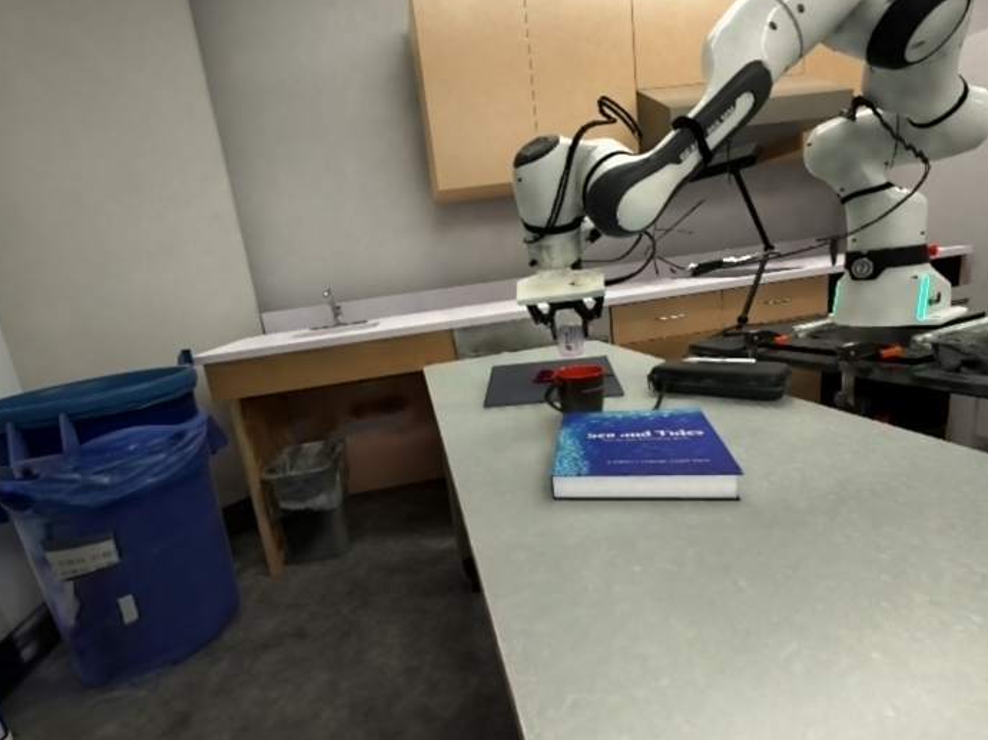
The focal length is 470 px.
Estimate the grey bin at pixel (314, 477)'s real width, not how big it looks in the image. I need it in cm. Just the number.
33.5
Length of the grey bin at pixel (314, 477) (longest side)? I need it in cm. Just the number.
49.6
